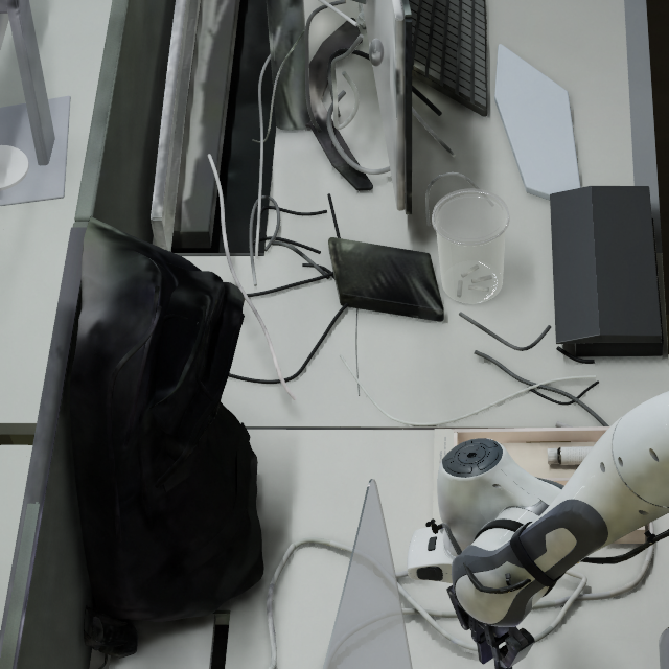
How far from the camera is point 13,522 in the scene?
3250 millimetres

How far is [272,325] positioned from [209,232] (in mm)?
250

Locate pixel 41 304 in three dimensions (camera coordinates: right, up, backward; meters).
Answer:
(-0.430, 0.044, -3.529)

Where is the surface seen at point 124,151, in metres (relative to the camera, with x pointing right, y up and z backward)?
(-0.293, 0.256, -3.362)

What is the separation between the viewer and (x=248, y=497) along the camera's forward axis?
3.18m

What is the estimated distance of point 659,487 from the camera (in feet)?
7.91

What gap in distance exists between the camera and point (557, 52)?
385.7 centimetres

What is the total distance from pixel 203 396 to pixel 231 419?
27.3 cm

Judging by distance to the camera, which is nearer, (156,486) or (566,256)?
(156,486)

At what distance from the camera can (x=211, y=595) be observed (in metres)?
3.10

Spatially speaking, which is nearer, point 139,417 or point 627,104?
point 139,417

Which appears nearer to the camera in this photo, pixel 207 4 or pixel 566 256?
pixel 566 256

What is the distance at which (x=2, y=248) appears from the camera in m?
3.61

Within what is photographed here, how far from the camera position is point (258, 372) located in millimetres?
3415

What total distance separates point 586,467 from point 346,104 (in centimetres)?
143.2

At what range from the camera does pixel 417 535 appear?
280.7cm

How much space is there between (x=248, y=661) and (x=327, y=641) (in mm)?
105

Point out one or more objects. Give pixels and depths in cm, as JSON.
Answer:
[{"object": "clear plastic container", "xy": [465, 280], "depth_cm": 344.2}, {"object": "pale angular slab", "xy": [518, 99], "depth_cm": 376.2}, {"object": "monitor", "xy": [384, 30], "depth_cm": 343.7}, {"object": "clear divider panel", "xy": [366, 586], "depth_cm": 274.8}, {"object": "dark grey angular box", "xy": [599, 276], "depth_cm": 343.5}, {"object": "black backpack", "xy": [163, 521], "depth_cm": 299.6}]
